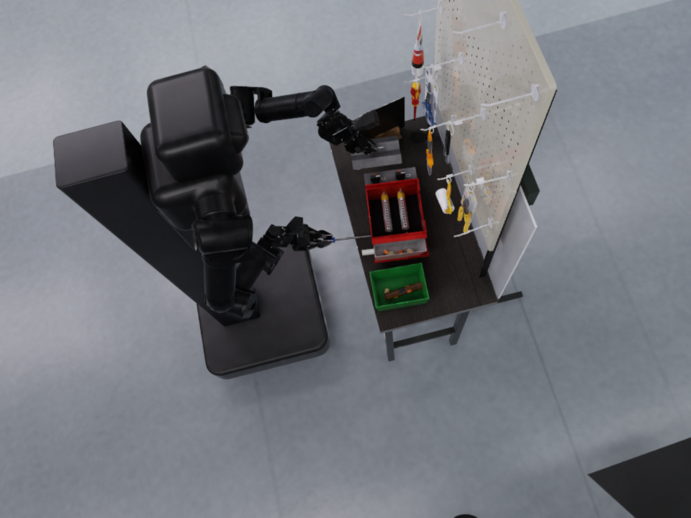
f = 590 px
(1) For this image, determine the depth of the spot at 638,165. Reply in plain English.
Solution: The camera is 3.02 metres from the spot at 638,165.
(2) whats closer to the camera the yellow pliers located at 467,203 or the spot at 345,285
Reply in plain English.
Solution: Looks like the yellow pliers located at 467,203.
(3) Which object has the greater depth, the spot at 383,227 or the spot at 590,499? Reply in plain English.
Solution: The spot at 590,499, by depth.
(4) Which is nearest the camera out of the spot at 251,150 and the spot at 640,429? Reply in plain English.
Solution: The spot at 640,429, it seems.
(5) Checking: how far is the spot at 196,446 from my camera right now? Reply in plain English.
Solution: Depth: 2.75 metres.
